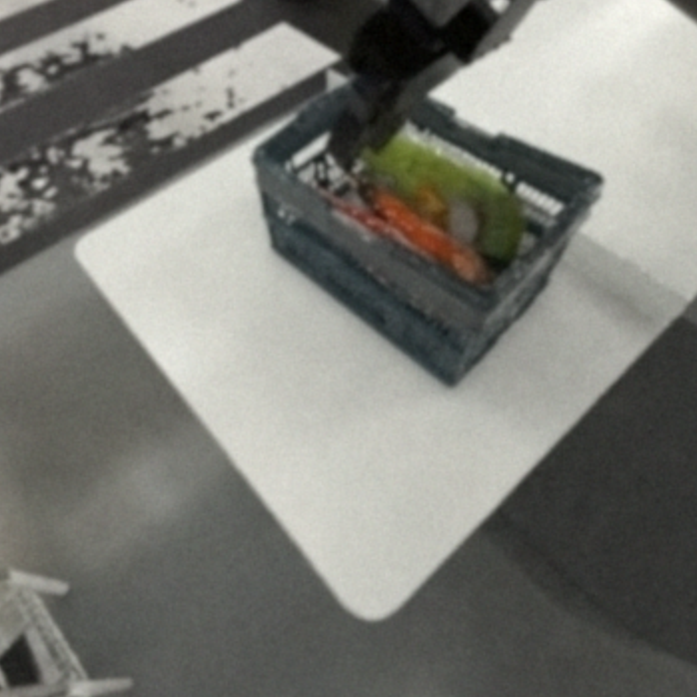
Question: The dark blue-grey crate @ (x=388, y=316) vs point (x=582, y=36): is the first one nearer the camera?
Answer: yes

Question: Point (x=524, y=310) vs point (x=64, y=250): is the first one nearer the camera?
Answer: yes

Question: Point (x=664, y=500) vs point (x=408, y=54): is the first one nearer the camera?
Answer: no

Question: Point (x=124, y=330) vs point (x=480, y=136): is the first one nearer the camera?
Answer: no

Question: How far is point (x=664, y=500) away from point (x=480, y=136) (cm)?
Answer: roughly 69.1 centimeters

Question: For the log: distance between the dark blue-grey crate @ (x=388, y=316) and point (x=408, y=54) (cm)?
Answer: That's roughly 27.8 centimeters.

